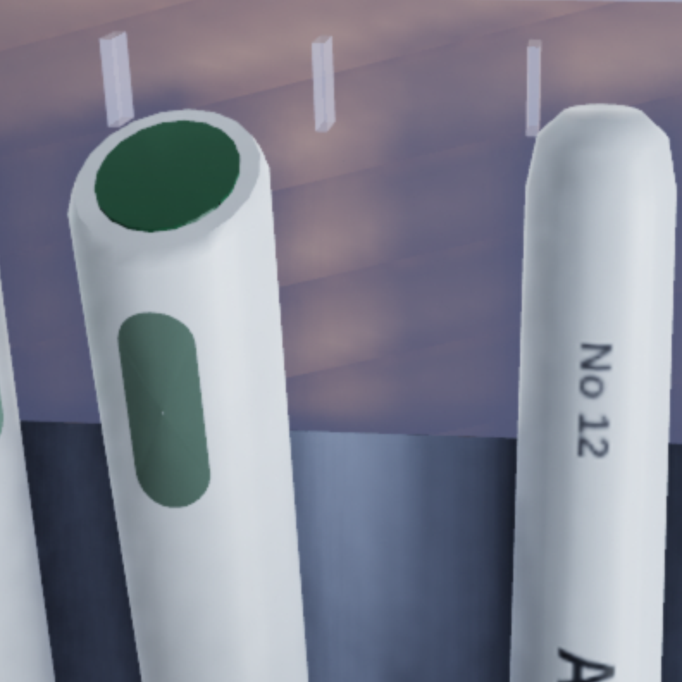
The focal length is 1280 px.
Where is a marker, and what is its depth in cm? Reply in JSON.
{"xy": [613, 610], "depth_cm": 8.8}
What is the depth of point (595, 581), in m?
0.087
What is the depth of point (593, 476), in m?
0.085
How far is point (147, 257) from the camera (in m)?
0.079
